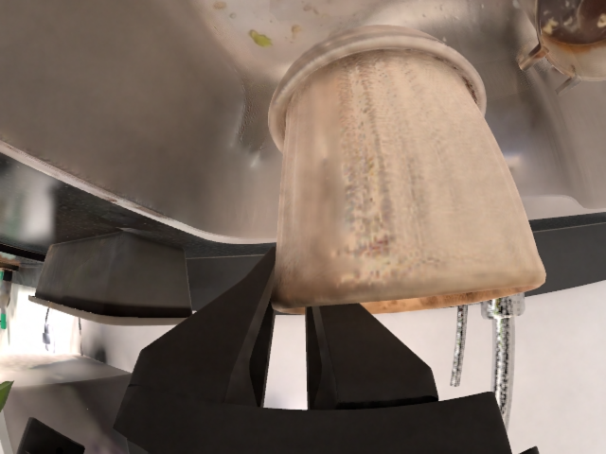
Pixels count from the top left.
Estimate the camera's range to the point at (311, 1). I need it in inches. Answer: 9.2
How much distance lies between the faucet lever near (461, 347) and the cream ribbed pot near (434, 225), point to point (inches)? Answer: 9.1
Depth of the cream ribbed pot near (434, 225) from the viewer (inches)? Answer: 2.2
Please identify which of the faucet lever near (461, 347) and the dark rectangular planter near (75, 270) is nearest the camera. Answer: faucet lever
